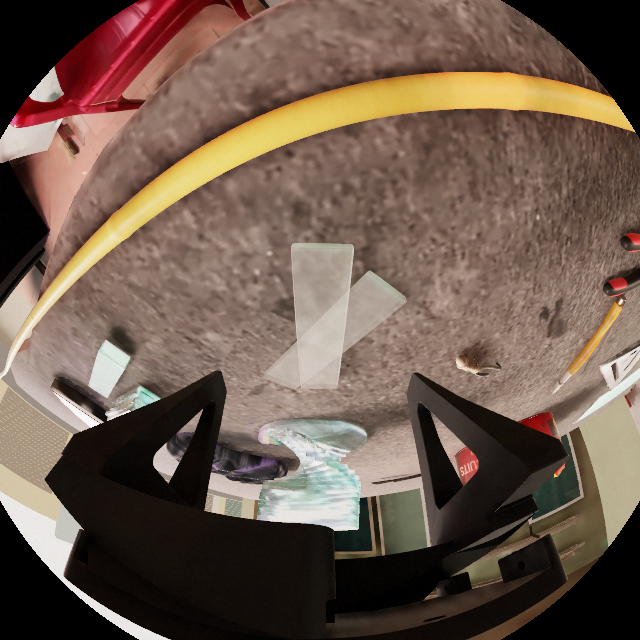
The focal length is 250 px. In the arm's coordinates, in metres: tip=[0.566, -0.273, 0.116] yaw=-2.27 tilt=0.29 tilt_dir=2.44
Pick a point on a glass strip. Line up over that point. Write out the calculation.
Glass strip: pixel (316, 336)
Spot straight below the gripper: (317, 326)
Offset right in the image ≈ -0.001 m
Offset up in the image ≈ -0.008 m
Image right, in the arm's axes = (cos(yaw), sin(yaw)) = (cos(-2.27), sin(-2.27)) = (-0.644, -0.765)
Image up, in the arm's axes = (-sin(yaw), cos(yaw)) = (0.765, -0.644)
Move = offset right × image right + offset up × image up = -0.001 × (-0.644, -0.765) + (-0.008) × (0.765, -0.644) = (-0.005, 0.006) m
Goal = tip + move = (0.566, -0.273) + (-0.005, 0.006) = (0.561, -0.267) m
Distance to move = √((-0.005)² + 0.006²) = 0.008 m
Lined up before moving (within 0.02 m)? 0.008 < 0.02, so yes
